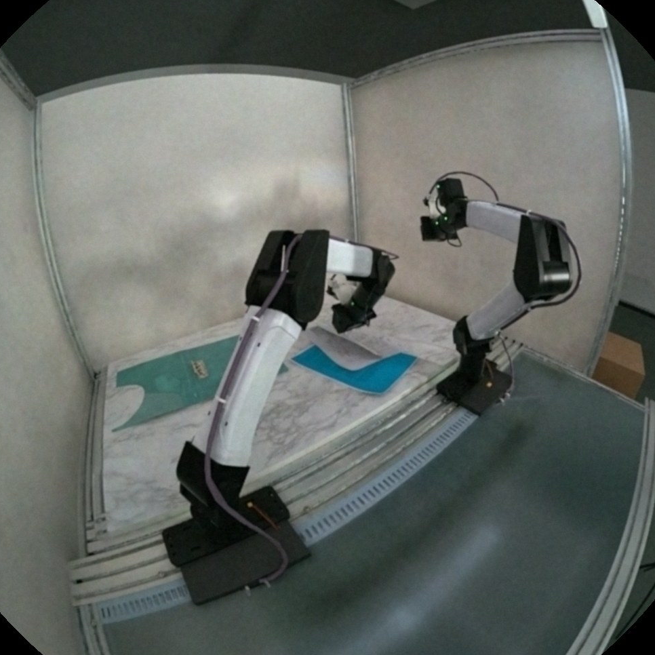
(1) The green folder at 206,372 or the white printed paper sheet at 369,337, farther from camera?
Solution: The white printed paper sheet is farther.
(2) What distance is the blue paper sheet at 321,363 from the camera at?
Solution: Approximately 788 mm.
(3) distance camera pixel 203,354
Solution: The depth is 863 mm.
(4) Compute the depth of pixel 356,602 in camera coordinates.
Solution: That's 257 mm.
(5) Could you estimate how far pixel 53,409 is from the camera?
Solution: 457 mm or so.
